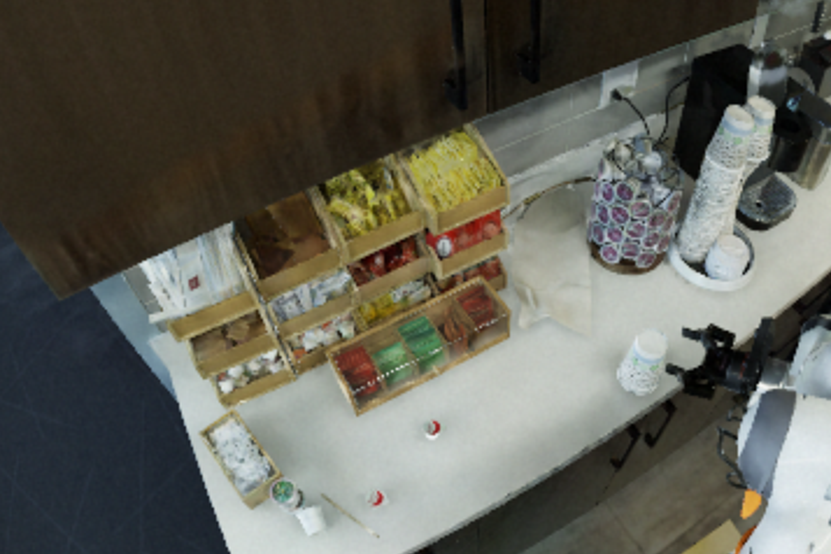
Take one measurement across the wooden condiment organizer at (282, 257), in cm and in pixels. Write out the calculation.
Real size ≈ 52.5 cm
Edge pixels: (187, 348), (423, 204)
Size in the image = √((423 − 187)² + (348 − 204)²) = 276 px
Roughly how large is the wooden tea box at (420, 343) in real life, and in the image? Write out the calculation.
Real size ≈ 36.4 cm
Edge pixels: (339, 385), (504, 302)
Size in the image = √((504 − 339)² + (385 − 302)²) = 185 px
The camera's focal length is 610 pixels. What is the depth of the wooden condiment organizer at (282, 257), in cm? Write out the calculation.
Distance from the camera = focal length × real size / size in the image = 610 × 52.5 / 276 = 116.0 cm
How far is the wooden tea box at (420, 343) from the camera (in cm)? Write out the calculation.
Distance from the camera = focal length × real size / size in the image = 610 × 36.4 / 185 = 120.0 cm
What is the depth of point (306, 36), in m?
0.599
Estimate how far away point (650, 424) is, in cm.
131.3
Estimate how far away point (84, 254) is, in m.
0.640
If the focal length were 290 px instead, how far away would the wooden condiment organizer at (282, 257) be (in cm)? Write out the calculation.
Distance from the camera = focal length × real size / size in the image = 290 × 52.5 / 276 = 55.2 cm
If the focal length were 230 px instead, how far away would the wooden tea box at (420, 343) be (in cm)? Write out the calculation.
Distance from the camera = focal length × real size / size in the image = 230 × 36.4 / 185 = 45.3 cm
